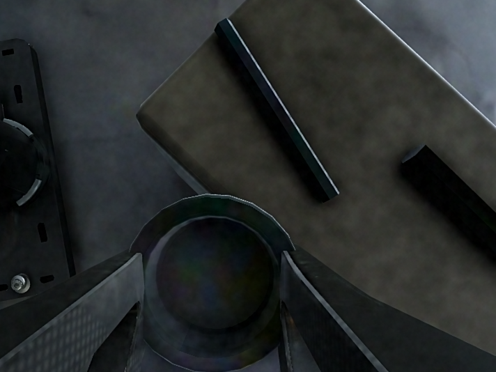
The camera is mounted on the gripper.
the thin hexagonal rod at x=258, y=83 depth estimate: 13.3 centimetres
fingertip plane to the dark hexagonal bar at x=421, y=162: 5.5 centimetres
end effector aim correction toward the thin hexagonal rod at x=258, y=83: 1.6 centimetres right; 3.4 centimetres up
L/R of the dark hexagonal bar at x=421, y=162 w.r.t. gripper: Right
the dark hexagonal bar at x=421, y=162 vert. offset from the tool axis, wrist cam: 0.7 centimetres up
